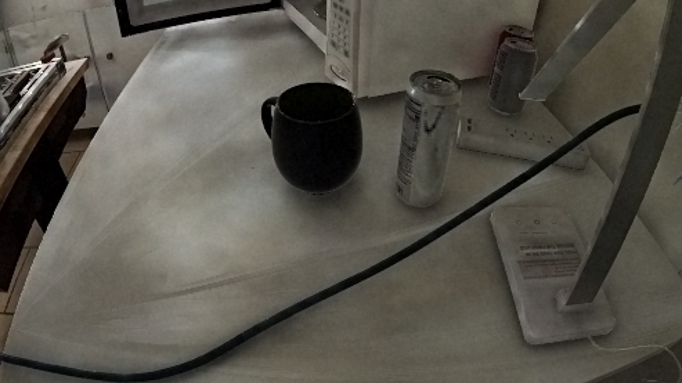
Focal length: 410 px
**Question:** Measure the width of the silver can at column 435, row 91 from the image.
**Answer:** 0.054 m.

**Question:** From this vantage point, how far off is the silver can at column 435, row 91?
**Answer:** 0.393 m.

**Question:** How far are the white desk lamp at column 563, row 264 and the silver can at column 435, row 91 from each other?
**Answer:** 0.230 m.

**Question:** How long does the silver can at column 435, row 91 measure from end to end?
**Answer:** 0.159 m.

